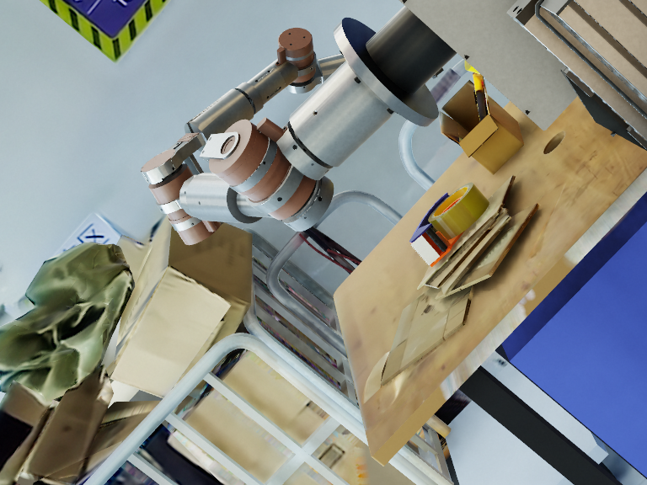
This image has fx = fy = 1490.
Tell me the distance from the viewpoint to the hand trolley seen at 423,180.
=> Around 11.7 ft.
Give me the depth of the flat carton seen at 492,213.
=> 8.1 ft from the camera.
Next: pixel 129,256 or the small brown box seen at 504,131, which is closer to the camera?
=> The small brown box seen at 504,131 sits closer.
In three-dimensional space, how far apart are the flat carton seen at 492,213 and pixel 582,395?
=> Best guess: 1.4 ft.
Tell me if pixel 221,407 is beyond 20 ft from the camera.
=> No
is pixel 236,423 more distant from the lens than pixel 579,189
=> Yes
